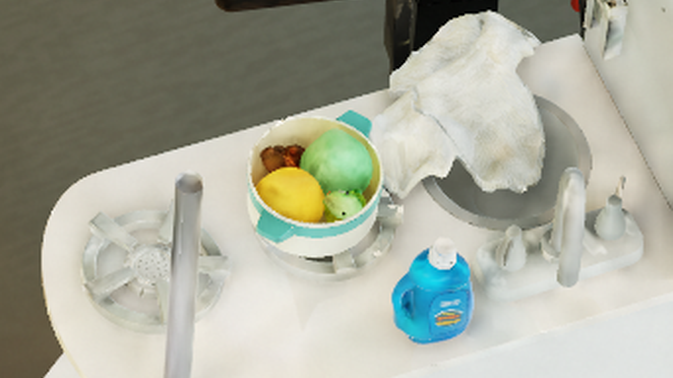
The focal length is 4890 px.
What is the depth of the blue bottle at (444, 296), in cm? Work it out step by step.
True span ≈ 7.4 cm
Edge pixels: (392, 296), (474, 296)
Apparent span = 474 - 392 = 82 px
Depth = focal length * true span / apparent span = 4890 * 7.4 / 82 = 441.3 cm
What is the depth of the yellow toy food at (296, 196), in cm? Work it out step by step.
True span ≈ 6.2 cm
Edge pixels: (265, 175), (322, 213)
Apparent span = sqrt((322 - 265)^2 + (213 - 175)^2) = 69 px
Depth = focal length * true span / apparent span = 4890 * 6.2 / 69 = 439.4 cm
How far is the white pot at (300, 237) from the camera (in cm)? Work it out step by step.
True span ≈ 13.2 cm
Edge pixels: (307, 116), (323, 255)
Apparent span = sqrt((323 - 307)^2 + (255 - 116)^2) = 140 px
Depth = focal length * true span / apparent span = 4890 * 13.2 / 140 = 461.1 cm
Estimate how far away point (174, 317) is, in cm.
424.1
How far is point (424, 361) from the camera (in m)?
4.410
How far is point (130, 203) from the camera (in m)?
4.517
